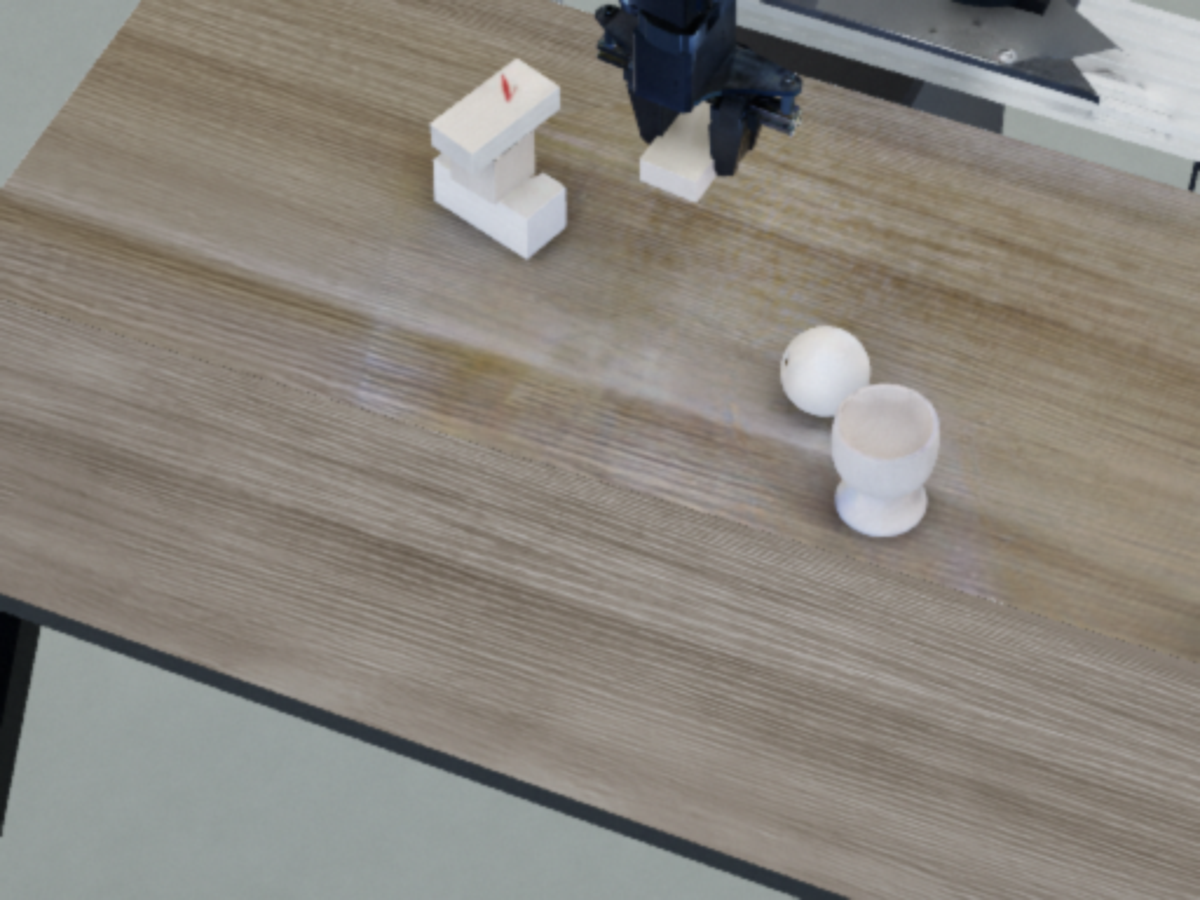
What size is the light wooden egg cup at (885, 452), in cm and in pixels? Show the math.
Physical size ≈ 7.1 cm
Opposite edges: (885, 384), (885, 536)
Apparent size = 536 - 384 = 152 px
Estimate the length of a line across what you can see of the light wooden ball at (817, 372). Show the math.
Physical size ≈ 4.2 cm
Opposite edges: (788, 398), (856, 340)
Apparent size = sqrt((856 - 788)^2 + (398 - 340)^2) = 89 px
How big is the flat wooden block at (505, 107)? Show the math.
Physical size ≈ 6.2 cm
Opposite edges: (445, 154), (545, 77)
Apparent size = sqrt((545 - 445)^2 + (154 - 77)^2) = 126 px
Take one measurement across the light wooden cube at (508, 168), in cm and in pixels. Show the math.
Physical size ≈ 3.6 cm
Opposite edges: (464, 185), (534, 159)
Apparent size = sqrt((534 - 464)^2 + (185 - 159)^2) = 75 px
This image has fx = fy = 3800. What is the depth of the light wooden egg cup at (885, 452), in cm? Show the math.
Distance from the camera = focal length * physical size / apparent size = 3800 * 7.1 / 152 = 177.5 cm
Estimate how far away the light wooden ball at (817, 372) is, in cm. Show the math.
Distance from the camera = focal length * physical size / apparent size = 3800 * 4.2 / 89 = 179.3 cm
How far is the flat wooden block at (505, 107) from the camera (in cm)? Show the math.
Distance from the camera = focal length * physical size / apparent size = 3800 * 6.2 / 126 = 187.0 cm
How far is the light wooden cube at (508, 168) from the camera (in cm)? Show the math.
Distance from the camera = focal length * physical size / apparent size = 3800 * 3.6 / 75 = 182.4 cm
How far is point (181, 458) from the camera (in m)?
1.604
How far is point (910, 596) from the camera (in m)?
1.553
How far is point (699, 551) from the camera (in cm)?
156.9
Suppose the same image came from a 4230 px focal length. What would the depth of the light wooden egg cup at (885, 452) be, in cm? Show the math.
Distance from the camera = focal length * physical size / apparent size = 4230 * 7.1 / 152 = 197.6 cm
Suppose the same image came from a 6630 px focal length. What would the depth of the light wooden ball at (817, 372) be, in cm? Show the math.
Distance from the camera = focal length * physical size / apparent size = 6630 * 4.2 / 89 = 312.9 cm
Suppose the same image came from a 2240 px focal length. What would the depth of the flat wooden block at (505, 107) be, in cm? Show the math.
Distance from the camera = focal length * physical size / apparent size = 2240 * 6.2 / 126 = 110.2 cm
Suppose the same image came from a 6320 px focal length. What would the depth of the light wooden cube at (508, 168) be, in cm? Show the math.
Distance from the camera = focal length * physical size / apparent size = 6320 * 3.6 / 75 = 303.4 cm
